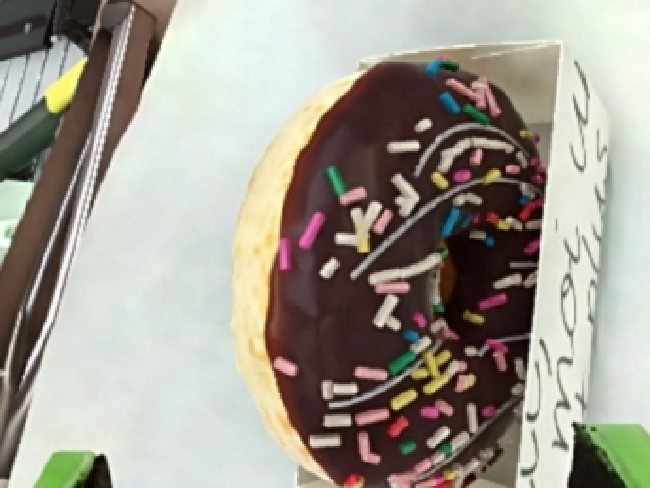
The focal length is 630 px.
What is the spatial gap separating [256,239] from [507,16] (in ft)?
0.367

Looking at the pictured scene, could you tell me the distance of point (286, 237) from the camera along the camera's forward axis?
0.365ft

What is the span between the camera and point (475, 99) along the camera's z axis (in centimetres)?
13.1

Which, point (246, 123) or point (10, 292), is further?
point (10, 292)

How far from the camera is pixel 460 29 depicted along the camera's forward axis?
0.613ft

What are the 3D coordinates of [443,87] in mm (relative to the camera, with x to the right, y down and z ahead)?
(24, -32, 127)

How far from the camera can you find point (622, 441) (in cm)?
7.3

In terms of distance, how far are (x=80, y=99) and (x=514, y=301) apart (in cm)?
24.0

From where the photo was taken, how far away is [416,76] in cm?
12.5

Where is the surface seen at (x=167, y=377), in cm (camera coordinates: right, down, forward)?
(-5.3, 4.4, 21.5)

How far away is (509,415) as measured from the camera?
0.494 feet

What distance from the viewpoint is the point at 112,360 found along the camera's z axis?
0.215m

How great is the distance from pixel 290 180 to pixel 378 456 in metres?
0.053

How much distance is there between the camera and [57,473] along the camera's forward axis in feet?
0.219

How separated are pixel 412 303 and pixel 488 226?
0.037m
